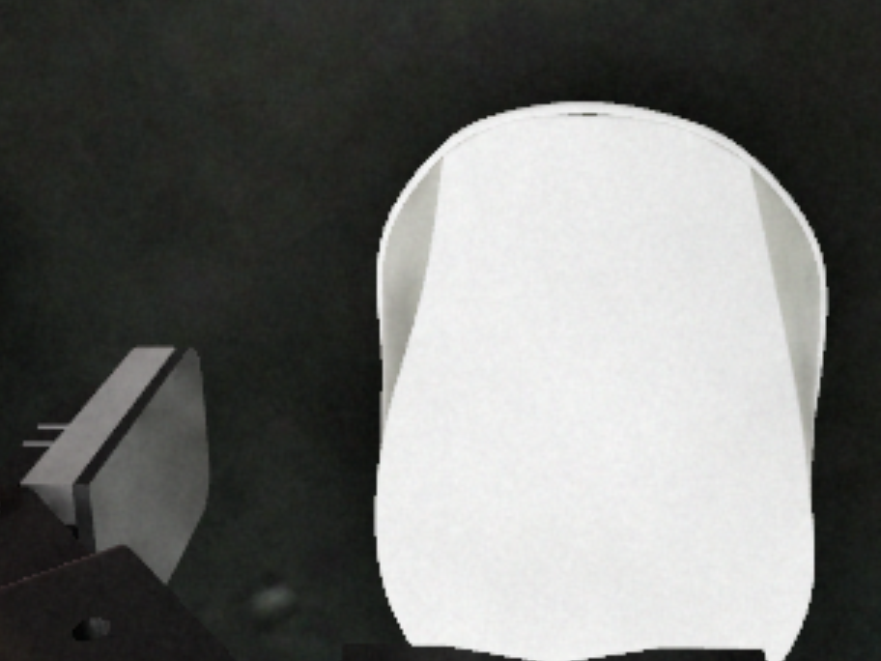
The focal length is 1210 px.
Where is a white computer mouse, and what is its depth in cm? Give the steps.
Pixel: (618, 247)
Edge pixels: (382, 375), (816, 392)
Span in pixels = sqrt((816 - 382)^2 + (392 - 375)^2) = 434 px
Actual span: about 5.5 cm
Distance = focal length * actual span / span in pixels = 1210 * 5.5 / 434 = 15.3 cm
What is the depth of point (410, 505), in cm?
15.7
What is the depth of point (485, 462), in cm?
14.7
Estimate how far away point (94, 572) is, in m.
0.087
